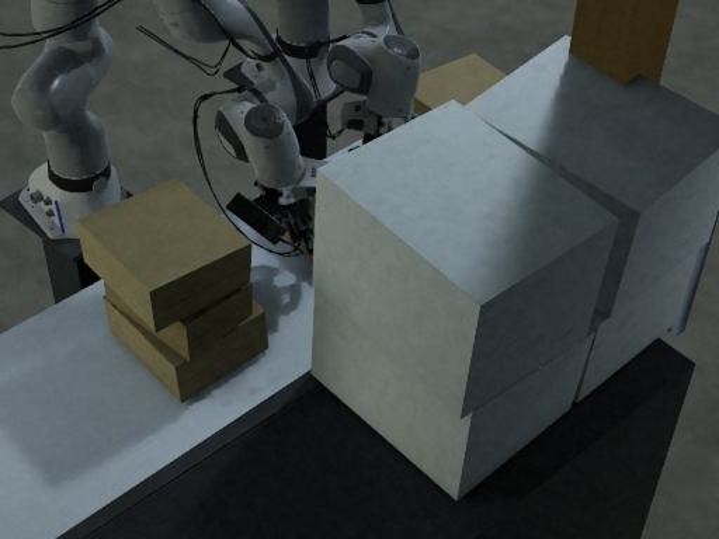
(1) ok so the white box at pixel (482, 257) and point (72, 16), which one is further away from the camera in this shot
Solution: point (72, 16)
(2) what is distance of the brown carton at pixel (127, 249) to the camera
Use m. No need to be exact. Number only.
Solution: 2.0
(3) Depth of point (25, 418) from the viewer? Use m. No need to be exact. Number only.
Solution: 2.1
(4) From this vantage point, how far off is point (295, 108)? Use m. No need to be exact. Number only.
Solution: 2.2
